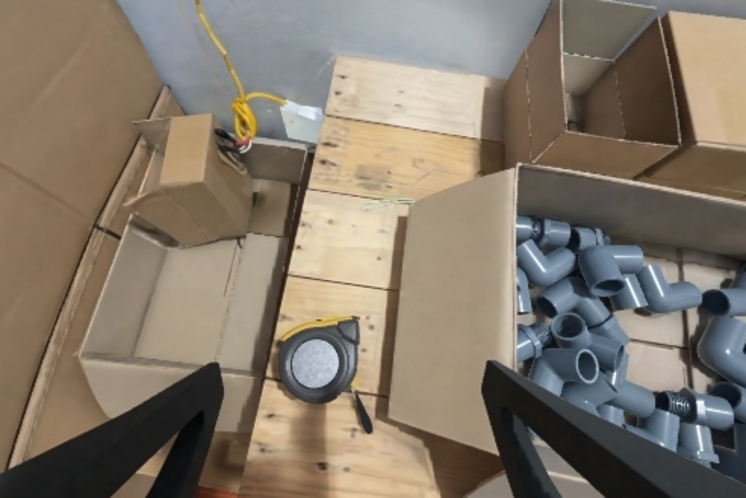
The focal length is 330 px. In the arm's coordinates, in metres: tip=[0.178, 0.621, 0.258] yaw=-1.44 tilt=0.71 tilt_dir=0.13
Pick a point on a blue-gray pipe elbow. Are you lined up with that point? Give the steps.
Blue-gray pipe elbow: at (571, 368)
Where the gripper would land, going straight down: (351, 366)
Offset right in the image ~ 0.173 m
Offset up in the image ~ -0.003 m
Image right, in the arm's axes = (cos(yaw), sin(yaw)) = (cos(-1.44), sin(-1.44)) = (0.130, -0.991)
Image up, in the arm's axes = (-sin(yaw), cos(yaw)) = (0.991, 0.130)
Move = offset right * image right + offset up * image up = 0.173 * (0.130, -0.991) + (-0.003) * (0.991, 0.130) = (0.020, -0.172) m
Goal = tip + move = (0.178, 0.621) + (0.020, -0.172) = (0.198, 0.449) m
Distance to move = sqrt(0.020**2 + (-0.172)**2) = 0.173 m
Lined up (within 0.02 m)? 0.173 >= 0.02, so no
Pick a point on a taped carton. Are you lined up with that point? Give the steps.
Taped carton: at (733, 118)
Where the gripper would land, going straight down: (351, 366)
Offset right in the image ~ 0.315 m
Offset up in the image ~ 0.194 m
Image right, in the arm's axes = (cos(yaw), sin(yaw)) = (cos(-1.44), sin(-1.44)) = (0.130, -0.991)
Image up, in the arm's axes = (-sin(yaw), cos(yaw)) = (0.991, 0.130)
Move = offset right * image right + offset up * image up = 0.315 * (0.130, -0.991) + 0.194 * (0.991, 0.130) = (0.233, -0.287) m
Goal = tip + move = (0.178, 0.621) + (0.233, -0.287) = (0.411, 0.334) m
Distance to move = sqrt(0.233**2 + (-0.287)**2) = 0.370 m
Lined up (within 0.02 m)? 0.370 >= 0.02, so no
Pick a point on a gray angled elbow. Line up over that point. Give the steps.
Gray angled elbow: at (743, 285)
Where the gripper would land, going straight down: (351, 366)
Offset right in the image ~ 0.364 m
Offset up in the image ~ 0.068 m
Image right, in the arm's axes = (cos(yaw), sin(yaw)) = (cos(-1.44), sin(-1.44)) = (0.130, -0.991)
Image up, in the arm's axes = (-sin(yaw), cos(yaw)) = (0.991, 0.130)
Move = offset right * image right + offset up * image up = 0.364 * (0.130, -0.991) + 0.068 * (0.991, 0.130) = (0.115, -0.352) m
Goal = tip + move = (0.178, 0.621) + (0.115, -0.352) = (0.293, 0.269) m
Distance to move = sqrt(0.115**2 + (-0.352)**2) = 0.370 m
Lined up before the move (within 0.02 m)? 0.370 >= 0.02, so no
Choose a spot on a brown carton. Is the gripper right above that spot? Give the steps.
Brown carton: at (547, 126)
Where the gripper would land, going straight down: (351, 366)
Offset right in the image ~ 0.172 m
Offset up in the image ~ 0.201 m
Image right, in the arm's axes = (cos(yaw), sin(yaw)) = (cos(-1.44), sin(-1.44)) = (0.130, -0.991)
Image up, in the arm's axes = (-sin(yaw), cos(yaw)) = (0.991, 0.130)
Move = offset right * image right + offset up * image up = 0.172 * (0.130, -0.991) + 0.201 * (0.991, 0.130) = (0.222, -0.144) m
Goal = tip + move = (0.178, 0.621) + (0.222, -0.144) = (0.400, 0.477) m
Distance to move = sqrt(0.222**2 + (-0.144)**2) = 0.265 m
Lined up (within 0.02 m)? 0.265 >= 0.02, so no
